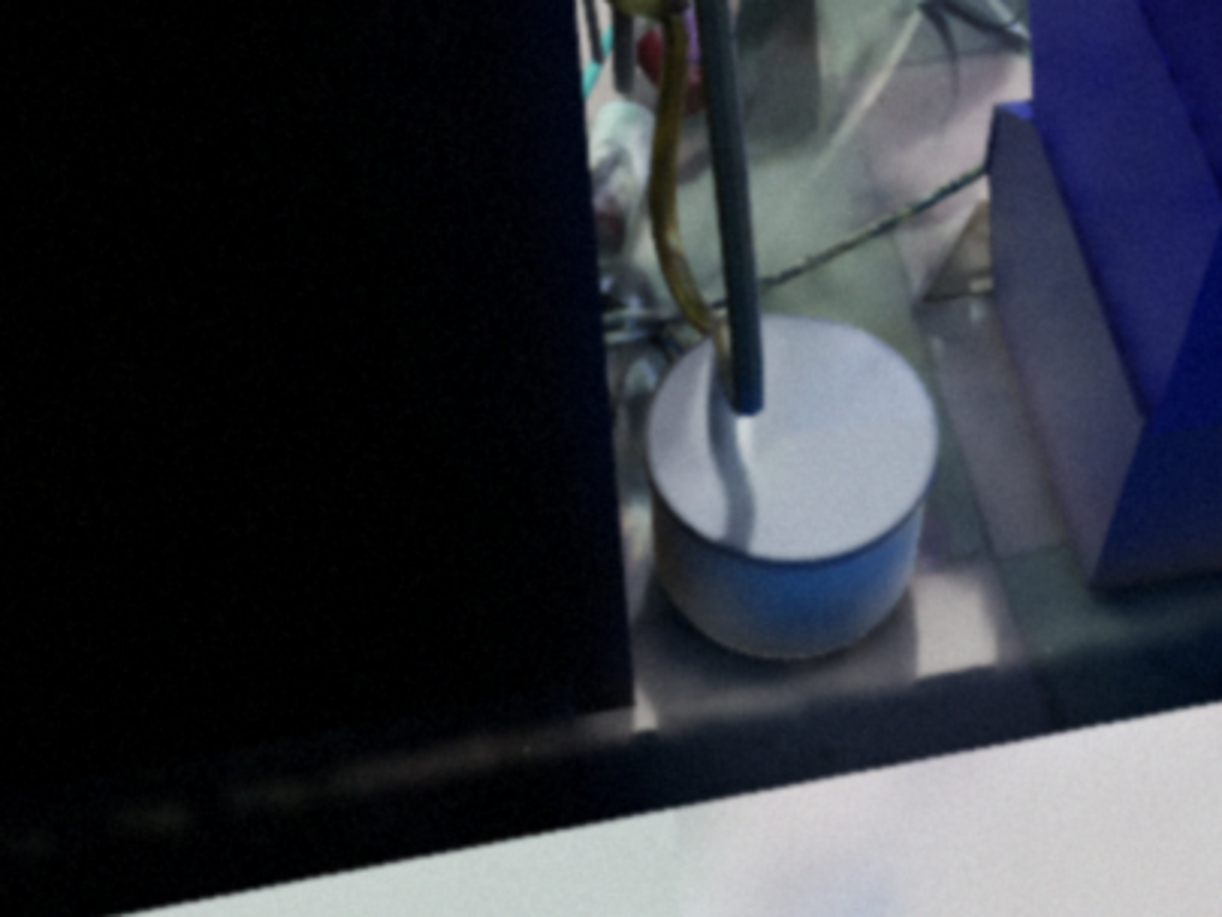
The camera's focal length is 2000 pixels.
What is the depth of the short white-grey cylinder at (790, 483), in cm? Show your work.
Physical size ≈ 14.6 cm
Edges: (790, 313), (790, 656)
Size in the image = 656 - 313 = 343 px
Depth = focal length · physical size / size in the image = 2000 · 14.6 / 343 = 85.1 cm
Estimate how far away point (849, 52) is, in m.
1.046
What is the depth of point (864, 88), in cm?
103.3
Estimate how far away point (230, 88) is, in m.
0.506
